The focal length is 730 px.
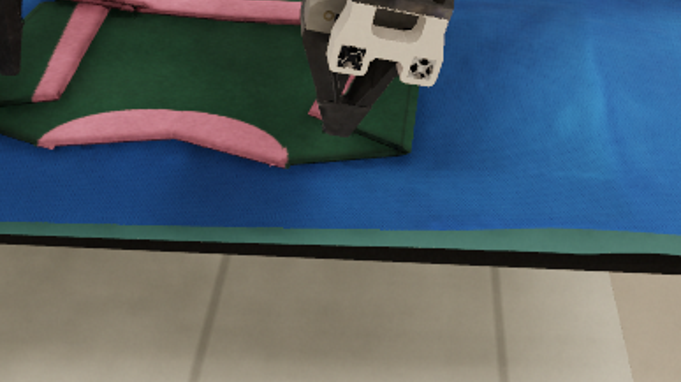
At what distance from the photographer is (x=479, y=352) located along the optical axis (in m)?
1.206

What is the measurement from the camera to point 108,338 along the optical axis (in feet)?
4.131

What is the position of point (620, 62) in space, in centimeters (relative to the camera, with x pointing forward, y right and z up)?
(51.1, 20.0, 9.2)

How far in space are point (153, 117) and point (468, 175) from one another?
191 millimetres

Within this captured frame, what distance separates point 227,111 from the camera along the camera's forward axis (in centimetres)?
46.3

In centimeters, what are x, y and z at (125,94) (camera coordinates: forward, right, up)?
(47.8, -12.9, 5.8)

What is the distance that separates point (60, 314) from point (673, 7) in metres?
1.097

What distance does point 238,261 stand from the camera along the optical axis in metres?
1.382

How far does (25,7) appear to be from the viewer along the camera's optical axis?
1.859 ft

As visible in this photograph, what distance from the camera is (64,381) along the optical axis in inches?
47.24

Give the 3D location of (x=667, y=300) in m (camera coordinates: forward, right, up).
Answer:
(1.276, 0.603, -0.200)

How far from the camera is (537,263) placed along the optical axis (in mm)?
402

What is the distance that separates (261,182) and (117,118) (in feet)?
0.333

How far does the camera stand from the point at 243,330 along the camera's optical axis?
126.2 cm

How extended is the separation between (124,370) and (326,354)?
0.321 metres

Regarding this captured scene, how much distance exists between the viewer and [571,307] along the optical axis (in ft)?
4.176

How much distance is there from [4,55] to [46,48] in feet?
0.256

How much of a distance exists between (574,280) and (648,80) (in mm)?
889
